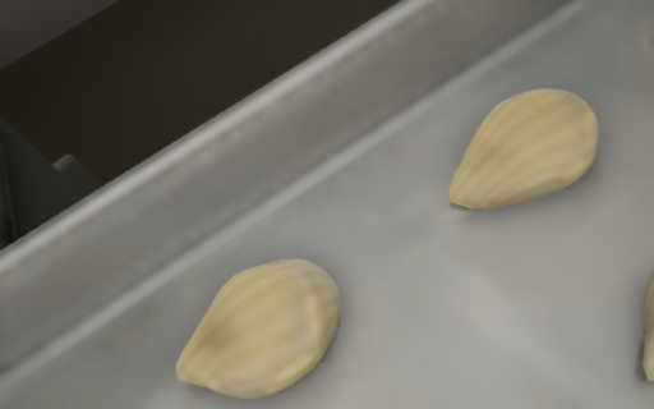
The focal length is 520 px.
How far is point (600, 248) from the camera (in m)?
0.115
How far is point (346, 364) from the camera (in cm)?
11.6
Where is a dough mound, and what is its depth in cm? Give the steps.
Location: (557, 123)
Endpoints: (456, 170), (597, 122)
Apparent size = √((597 − 456)² + (170 − 122)²) = 149 px
Actual size ≈ 3.4 cm
Depth = focal length × actual size ÷ apparent size = 520 × 3.4 ÷ 149 = 11.9 cm
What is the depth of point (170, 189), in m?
0.138
